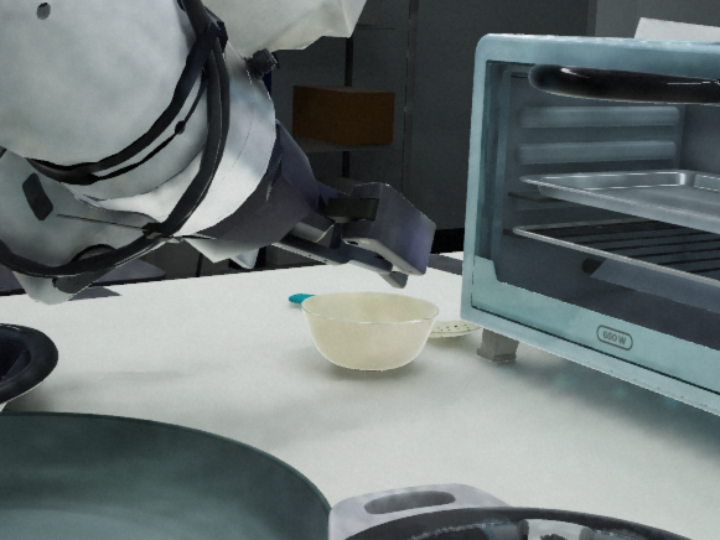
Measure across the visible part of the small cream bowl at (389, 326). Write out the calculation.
Physical size ≈ 7.1 cm
Opposite edges: (309, 331), (430, 331)
Apparent size = 430 - 309 = 121 px
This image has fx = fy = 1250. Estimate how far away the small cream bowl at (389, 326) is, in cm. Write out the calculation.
Distance from the camera = focal length · physical size / apparent size = 1250 · 7.1 / 121 = 73.3 cm
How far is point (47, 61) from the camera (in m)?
0.395
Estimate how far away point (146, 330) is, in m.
0.817
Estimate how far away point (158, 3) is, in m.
0.431
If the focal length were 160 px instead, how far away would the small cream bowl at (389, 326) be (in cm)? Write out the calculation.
Distance from the camera = focal length · physical size / apparent size = 160 · 7.1 / 121 = 9.4 cm
